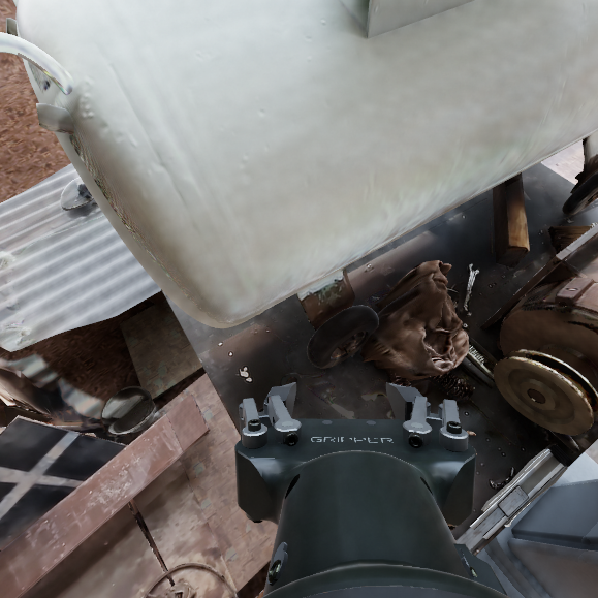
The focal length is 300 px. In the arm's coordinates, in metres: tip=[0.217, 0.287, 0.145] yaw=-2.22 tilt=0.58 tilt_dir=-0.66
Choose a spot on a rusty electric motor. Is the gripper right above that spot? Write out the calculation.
Rusty electric motor: at (556, 362)
Where the gripper would land: (335, 423)
Gap right in the image ≈ 0.223 m
Gap up in the image ≈ 0.044 m
Image right, in the arm's axes = (cos(yaw), sin(yaw)) = (cos(-2.22), sin(-2.22)) = (-0.605, -0.797)
Image up, in the arm's axes = (-sin(yaw), cos(yaw)) = (0.797, -0.605)
Move = gap right · image right + gap up · image up = 0.223 · (-0.605, -0.797) + 0.044 · (0.797, -0.605) = (-0.100, -0.204) m
New position = tip + move = (0.217, 0.287) + (-0.100, -0.204) = (0.117, 0.083) m
Distance to move = √((-0.100)² + (-0.204)²) = 0.227 m
Lined up (within 0.02 m)? 0.227 ≥ 0.02, so no
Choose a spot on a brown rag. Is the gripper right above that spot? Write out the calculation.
Brown rag: at (423, 319)
Where the gripper would land: (335, 423)
Gap right in the image ≈ 0.113 m
Gap up in the image ≈ 0.116 m
Image right, in the arm's axes = (cos(yaw), sin(yaw)) = (cos(-2.22), sin(-2.22)) = (-0.605, -0.797)
Image up, in the arm's axes = (-sin(yaw), cos(yaw)) = (0.797, -0.605)
Move = gap right · image right + gap up · image up = 0.113 · (-0.605, -0.797) + 0.116 · (0.797, -0.605) = (0.024, -0.160) m
New position = tip + move = (0.217, 0.287) + (0.024, -0.160) = (0.241, 0.127) m
Distance to move = √(0.024² + (-0.160)²) = 0.162 m
Lined up (within 0.02 m)? 0.162 ≥ 0.02, so no
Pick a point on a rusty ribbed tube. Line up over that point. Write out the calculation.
Rusty ribbed tube: at (466, 388)
Where the gripper would land: (335, 423)
Gap right in the image ≈ 0.179 m
Gap up in the image ≈ 0.044 m
Image right, in the arm's axes = (cos(yaw), sin(yaw)) = (cos(-2.22), sin(-2.22)) = (-0.605, -0.797)
Image up, in the arm's axes = (-sin(yaw), cos(yaw)) = (0.797, -0.605)
Move = gap right · image right + gap up · image up = 0.179 · (-0.605, -0.797) + 0.044 · (0.797, -0.605) = (-0.073, -0.169) m
New position = tip + move = (0.217, 0.287) + (-0.073, -0.169) = (0.144, 0.118) m
Distance to move = √((-0.073)² + (-0.169)²) = 0.184 m
Lined up to begin with (within 0.02 m)? 0.184 ≥ 0.02, so no
